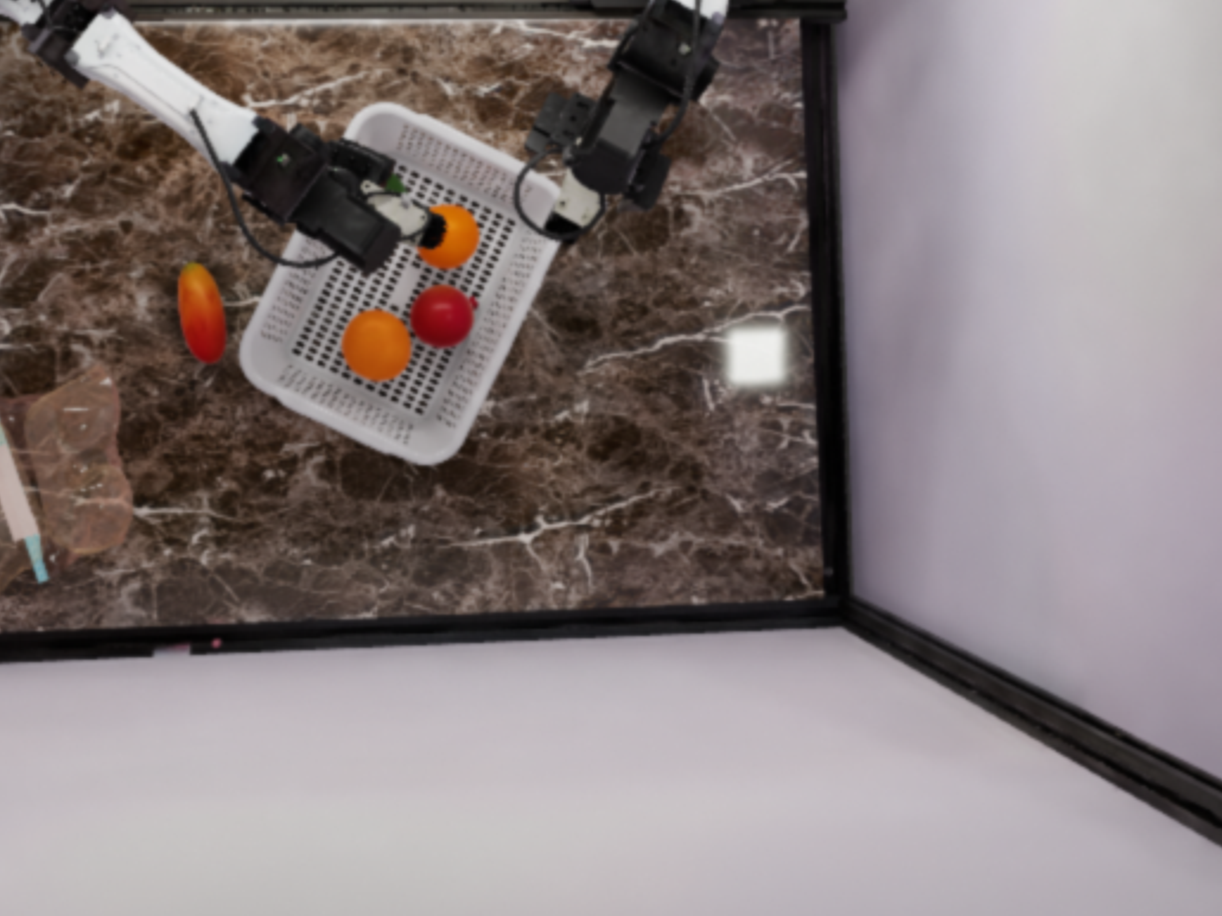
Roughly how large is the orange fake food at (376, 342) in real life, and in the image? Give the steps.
Actual size ≈ 8.3 cm
Edges: (376, 308), (376, 382)
Size in the image = 382 − 308 = 74 px
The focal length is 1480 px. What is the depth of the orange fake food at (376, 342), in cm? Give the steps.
Distance = focal length × actual size ÷ size in the image = 1480 × 8.3 ÷ 74 = 166.0 cm
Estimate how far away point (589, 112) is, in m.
1.449
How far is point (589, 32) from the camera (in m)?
1.780
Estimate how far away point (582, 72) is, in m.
1.776
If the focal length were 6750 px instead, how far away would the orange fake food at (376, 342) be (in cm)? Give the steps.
Distance = focal length × actual size ÷ size in the image = 6750 × 8.3 ÷ 74 = 757.1 cm
